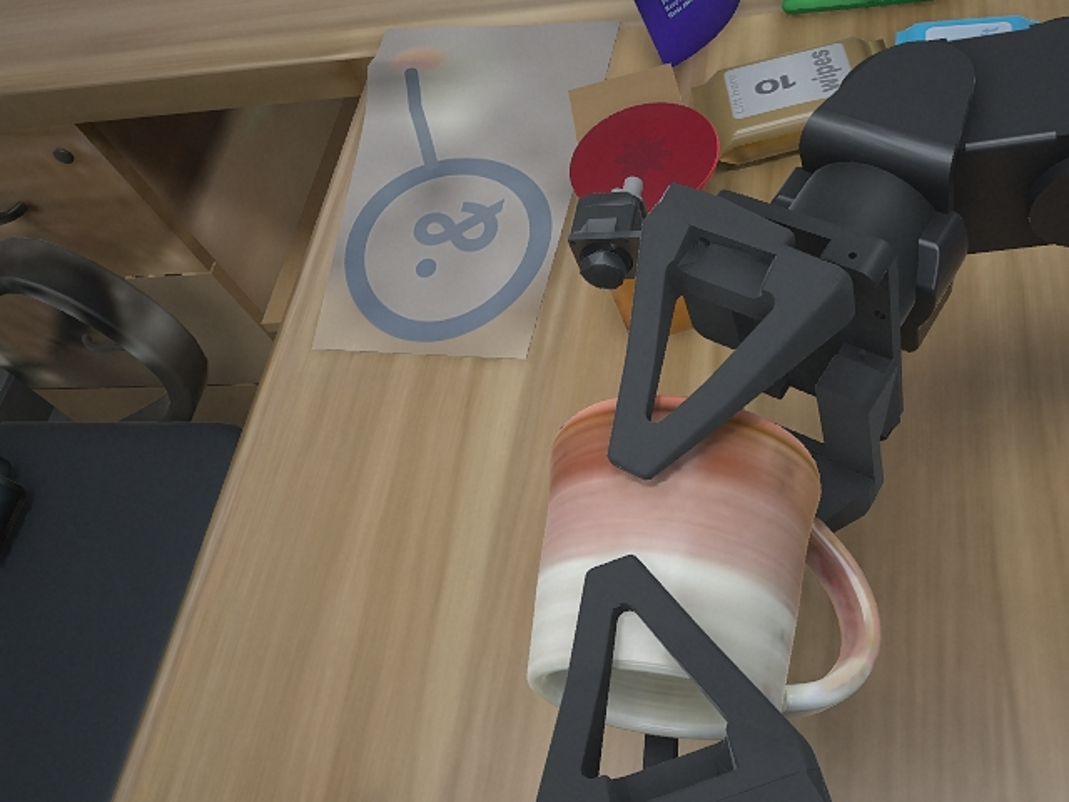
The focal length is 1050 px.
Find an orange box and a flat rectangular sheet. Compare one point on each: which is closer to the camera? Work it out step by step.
Orange box: at (653, 79), depth ~ 66.1 cm
Flat rectangular sheet: at (408, 258), depth ~ 73.6 cm
Depths: 66.1 < 73.6
Closer: orange box
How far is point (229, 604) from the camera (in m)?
0.623
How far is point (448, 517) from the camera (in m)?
0.620
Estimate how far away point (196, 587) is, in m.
0.634
